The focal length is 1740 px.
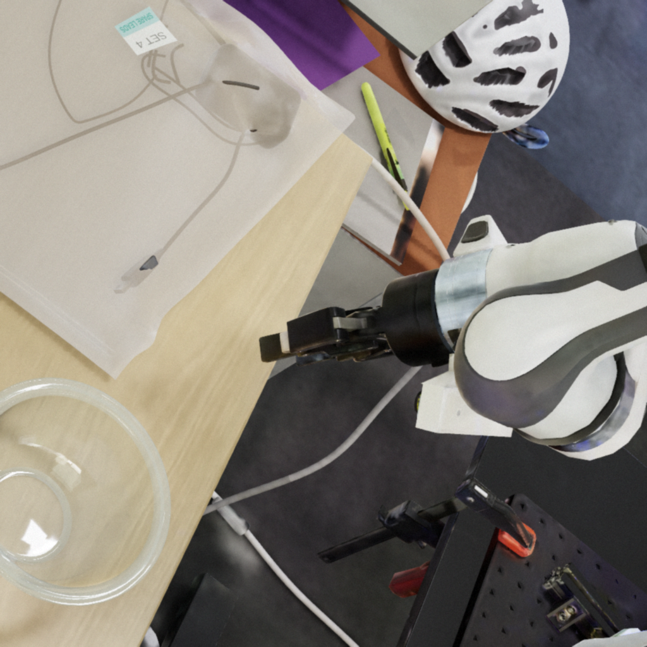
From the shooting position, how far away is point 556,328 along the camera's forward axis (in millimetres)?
1216

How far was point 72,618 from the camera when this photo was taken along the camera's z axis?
136.3 centimetres

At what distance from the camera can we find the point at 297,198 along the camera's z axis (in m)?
1.665

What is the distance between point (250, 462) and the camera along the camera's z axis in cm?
241.5

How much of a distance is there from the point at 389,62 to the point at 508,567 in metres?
0.695

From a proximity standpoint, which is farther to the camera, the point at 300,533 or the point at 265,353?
the point at 300,533

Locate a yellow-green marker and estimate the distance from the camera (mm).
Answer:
(365, 91), 1975 mm

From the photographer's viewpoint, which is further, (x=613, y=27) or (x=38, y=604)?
(x=613, y=27)

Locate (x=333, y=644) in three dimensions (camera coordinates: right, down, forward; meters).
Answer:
(0.013, 0.440, 2.383)

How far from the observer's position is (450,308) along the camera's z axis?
136.6 cm

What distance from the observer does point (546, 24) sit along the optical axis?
204.8 cm

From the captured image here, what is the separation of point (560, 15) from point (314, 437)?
0.738 metres

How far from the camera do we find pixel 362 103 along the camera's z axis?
6.485 feet

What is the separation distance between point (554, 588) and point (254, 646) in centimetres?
78.2

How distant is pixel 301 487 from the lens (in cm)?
245.0

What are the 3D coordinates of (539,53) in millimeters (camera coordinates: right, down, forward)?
(254, -317, 2035)

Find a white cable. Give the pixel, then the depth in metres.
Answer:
(226, 513), 2.345 metres

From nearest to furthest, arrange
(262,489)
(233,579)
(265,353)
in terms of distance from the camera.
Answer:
(265,353)
(262,489)
(233,579)

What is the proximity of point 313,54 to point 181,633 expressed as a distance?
758 mm
